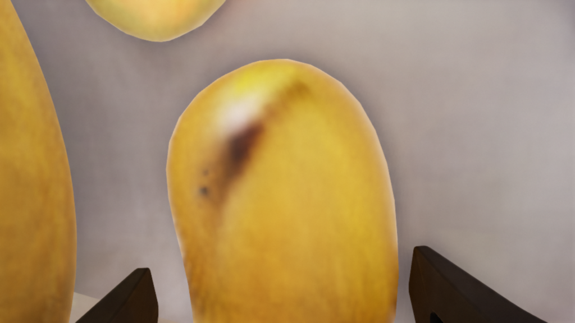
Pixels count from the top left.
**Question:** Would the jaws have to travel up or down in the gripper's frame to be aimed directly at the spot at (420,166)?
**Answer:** up

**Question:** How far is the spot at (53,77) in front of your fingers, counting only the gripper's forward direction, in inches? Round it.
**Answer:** 2 in

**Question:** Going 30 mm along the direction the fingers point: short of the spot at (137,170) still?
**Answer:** yes

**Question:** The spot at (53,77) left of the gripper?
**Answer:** yes

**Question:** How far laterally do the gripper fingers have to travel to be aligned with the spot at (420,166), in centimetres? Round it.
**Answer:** right by 4 cm

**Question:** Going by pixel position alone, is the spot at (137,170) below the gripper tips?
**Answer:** no

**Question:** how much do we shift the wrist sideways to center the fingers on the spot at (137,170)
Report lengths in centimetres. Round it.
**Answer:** left by 4 cm

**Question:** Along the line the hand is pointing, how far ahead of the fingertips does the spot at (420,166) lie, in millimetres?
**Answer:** 17 mm

